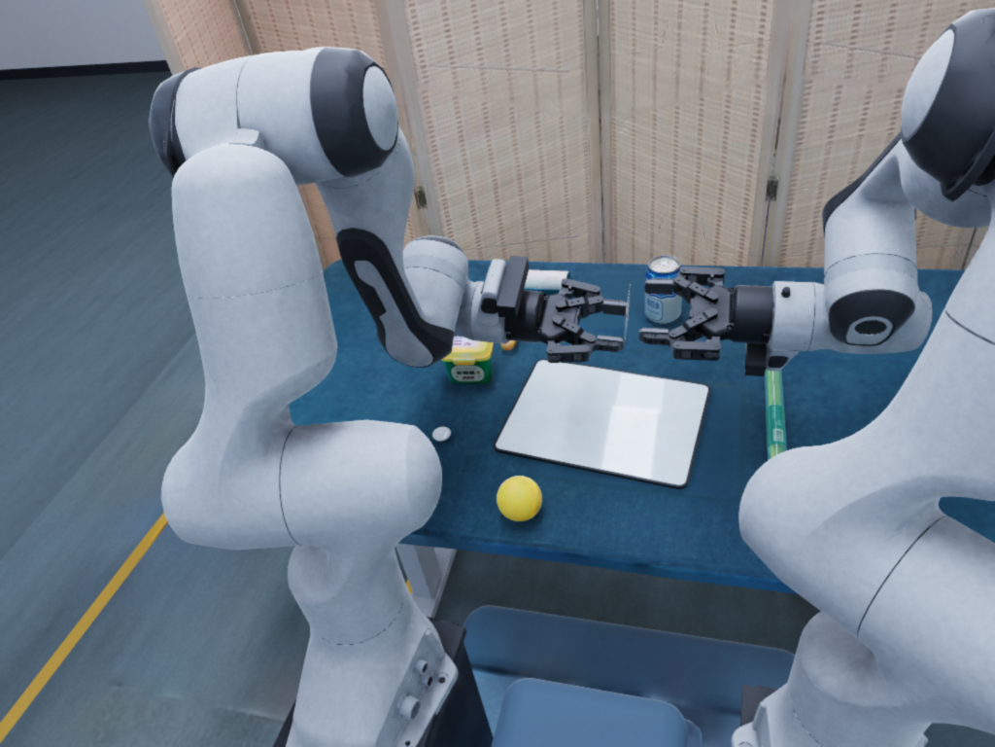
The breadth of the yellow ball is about 63 mm.
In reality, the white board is 300 mm wide.
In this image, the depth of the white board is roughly 1156 mm.
